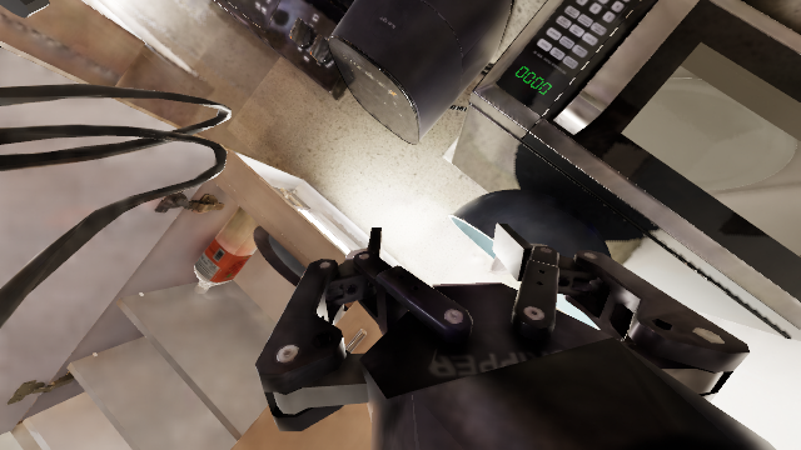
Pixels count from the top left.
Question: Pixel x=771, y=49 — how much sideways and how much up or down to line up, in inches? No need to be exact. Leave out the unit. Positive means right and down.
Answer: (15, -6)

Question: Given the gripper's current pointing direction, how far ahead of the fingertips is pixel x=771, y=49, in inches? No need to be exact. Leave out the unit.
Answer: 5

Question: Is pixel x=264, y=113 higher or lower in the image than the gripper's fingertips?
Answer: higher

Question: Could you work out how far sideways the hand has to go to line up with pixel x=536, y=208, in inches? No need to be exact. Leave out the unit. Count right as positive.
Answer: 7

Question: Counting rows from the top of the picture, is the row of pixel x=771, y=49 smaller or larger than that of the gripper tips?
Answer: smaller

